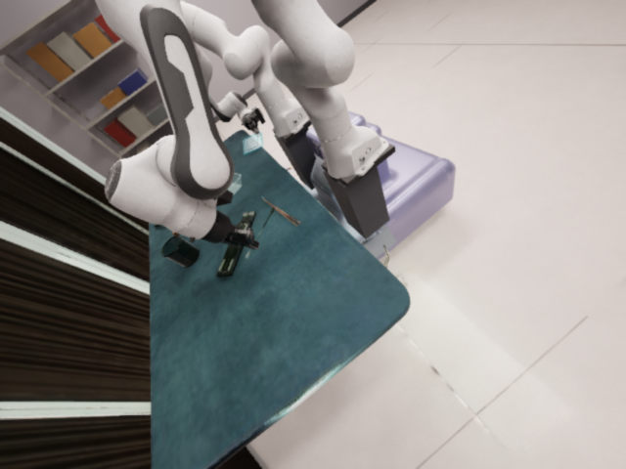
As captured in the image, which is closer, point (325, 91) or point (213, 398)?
point (213, 398)

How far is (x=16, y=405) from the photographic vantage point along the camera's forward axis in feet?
2.142

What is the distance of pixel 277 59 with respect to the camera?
1.892 feet

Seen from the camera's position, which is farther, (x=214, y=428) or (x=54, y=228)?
(x=54, y=228)

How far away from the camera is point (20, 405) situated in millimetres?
657

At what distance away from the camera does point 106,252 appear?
3.900ft

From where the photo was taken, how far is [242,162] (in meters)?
1.177

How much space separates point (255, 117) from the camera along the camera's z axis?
52.71 inches

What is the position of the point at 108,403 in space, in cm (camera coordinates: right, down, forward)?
(-74.8, 61.6, 84.1)

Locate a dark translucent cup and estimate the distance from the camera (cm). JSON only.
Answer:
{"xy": [175, 245], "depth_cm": 88.7}

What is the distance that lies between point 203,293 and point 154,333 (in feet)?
0.673

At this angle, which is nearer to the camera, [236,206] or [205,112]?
[205,112]

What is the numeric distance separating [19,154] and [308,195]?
1145mm

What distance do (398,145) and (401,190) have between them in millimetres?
361

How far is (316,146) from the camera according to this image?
101.1 cm

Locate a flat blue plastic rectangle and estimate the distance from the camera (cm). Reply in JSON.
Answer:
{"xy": [251, 147], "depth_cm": 120.2}

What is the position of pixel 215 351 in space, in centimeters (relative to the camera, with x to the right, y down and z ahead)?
(-26.5, 31.9, 62.9)

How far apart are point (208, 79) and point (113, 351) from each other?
132.5 centimetres

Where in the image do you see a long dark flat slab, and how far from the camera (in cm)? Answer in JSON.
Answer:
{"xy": [229, 266], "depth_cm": 76.8}

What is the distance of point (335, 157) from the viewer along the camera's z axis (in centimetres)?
73.3
